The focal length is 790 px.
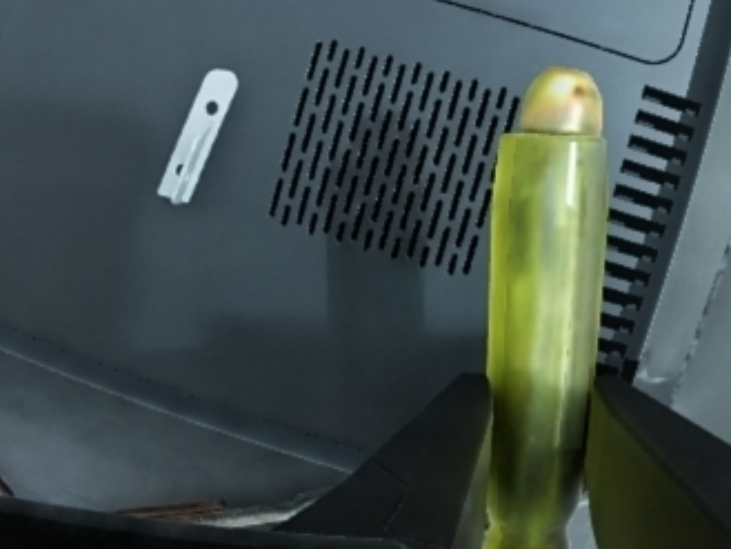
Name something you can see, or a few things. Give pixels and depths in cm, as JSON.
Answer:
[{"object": "long silver bracket", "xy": [189, 143], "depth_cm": 14.5}]

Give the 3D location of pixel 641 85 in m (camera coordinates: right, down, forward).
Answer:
(0.050, -0.034, 0.135)

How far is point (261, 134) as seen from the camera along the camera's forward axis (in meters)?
0.145

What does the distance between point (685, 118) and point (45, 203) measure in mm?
126

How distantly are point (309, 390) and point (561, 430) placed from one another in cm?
6.4

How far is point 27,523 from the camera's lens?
0.039 meters

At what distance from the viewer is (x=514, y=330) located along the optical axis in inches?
3.88

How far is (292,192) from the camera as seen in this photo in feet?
0.493

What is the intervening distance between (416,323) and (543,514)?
0.173 ft

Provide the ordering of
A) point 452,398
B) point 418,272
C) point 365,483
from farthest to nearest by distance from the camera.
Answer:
point 418,272
point 452,398
point 365,483

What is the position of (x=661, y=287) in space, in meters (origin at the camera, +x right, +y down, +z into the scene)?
(0.056, 0.003, 0.144)

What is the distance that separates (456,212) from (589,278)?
50 mm

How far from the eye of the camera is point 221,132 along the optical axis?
0.479ft

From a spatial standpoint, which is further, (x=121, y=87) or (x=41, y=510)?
(x=121, y=87)

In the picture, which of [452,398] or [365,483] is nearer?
[365,483]

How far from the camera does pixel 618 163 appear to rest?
13.8cm

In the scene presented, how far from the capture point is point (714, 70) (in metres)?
0.134

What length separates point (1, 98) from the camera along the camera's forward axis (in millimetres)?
151
